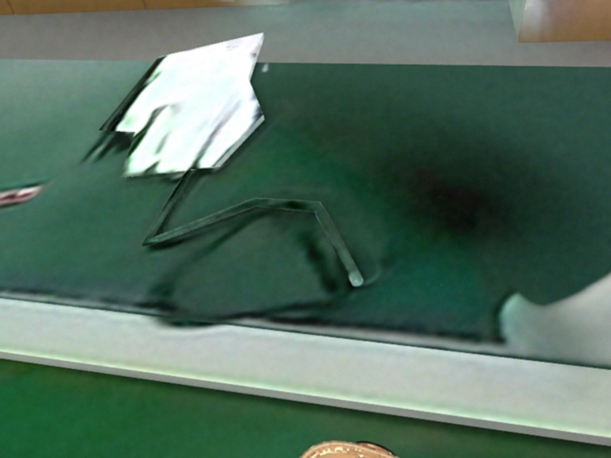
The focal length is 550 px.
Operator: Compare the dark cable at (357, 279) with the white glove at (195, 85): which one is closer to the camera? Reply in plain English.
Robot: The nearer one is the dark cable.
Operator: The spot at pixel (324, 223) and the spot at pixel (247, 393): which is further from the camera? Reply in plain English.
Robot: The spot at pixel (324, 223) sits farther back.
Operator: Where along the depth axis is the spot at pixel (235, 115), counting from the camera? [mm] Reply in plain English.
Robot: Estimated at 419 millimeters.
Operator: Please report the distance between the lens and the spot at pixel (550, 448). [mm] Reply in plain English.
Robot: Approximately 247 millimeters.
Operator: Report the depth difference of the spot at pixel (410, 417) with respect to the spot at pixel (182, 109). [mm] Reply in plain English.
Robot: Looks like -170 millimeters.
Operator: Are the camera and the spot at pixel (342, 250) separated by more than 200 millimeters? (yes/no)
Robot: Yes
